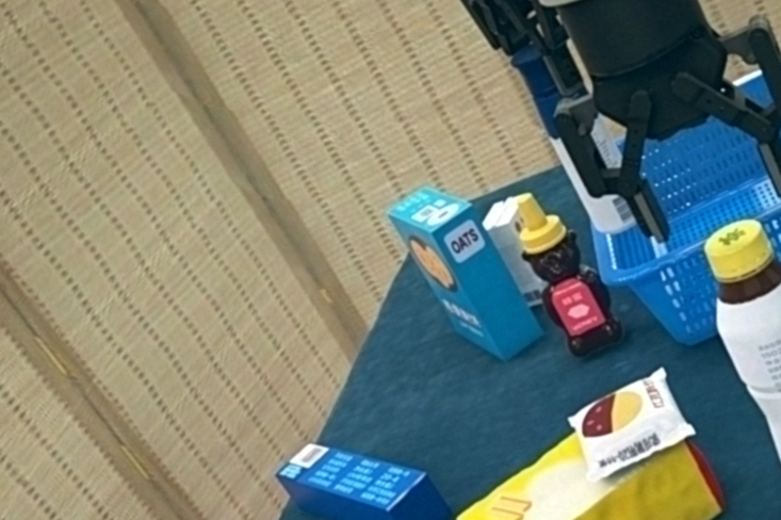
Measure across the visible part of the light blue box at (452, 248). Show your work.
Real size ≈ 20.4 cm
Endpoints: (418, 191), (516, 354)
Size in pixels = √((516 − 418)² + (354 − 191)²) = 190 px
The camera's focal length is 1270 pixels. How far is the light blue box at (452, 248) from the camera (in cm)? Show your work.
Distance from the camera = focal length × real size ÷ size in pixels = 1270 × 20.4 ÷ 190 = 136.4 cm
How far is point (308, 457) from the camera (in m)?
1.236
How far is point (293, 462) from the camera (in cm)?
124.2
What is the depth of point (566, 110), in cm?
76.2
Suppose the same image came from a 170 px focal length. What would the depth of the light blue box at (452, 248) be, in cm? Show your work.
Distance from the camera = focal length × real size ÷ size in pixels = 170 × 20.4 ÷ 190 = 18.3 cm
